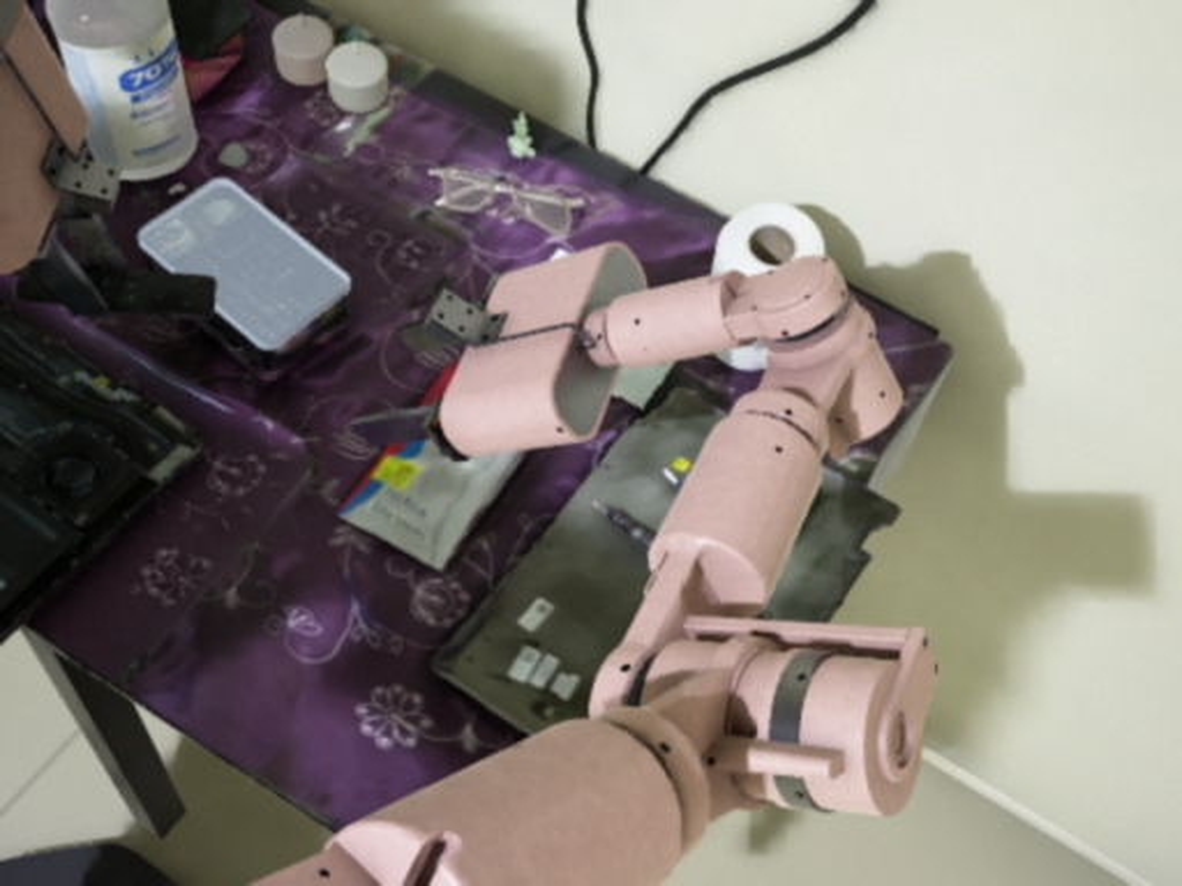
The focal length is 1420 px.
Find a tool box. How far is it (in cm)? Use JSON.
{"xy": [204, 231], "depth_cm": 113.0}
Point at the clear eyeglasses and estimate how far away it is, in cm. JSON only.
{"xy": [458, 181], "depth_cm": 122.8}
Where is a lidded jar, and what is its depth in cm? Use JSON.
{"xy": [317, 72], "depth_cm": 128.2}
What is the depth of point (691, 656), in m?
0.641
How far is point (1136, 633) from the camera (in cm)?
137.9
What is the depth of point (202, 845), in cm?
166.0
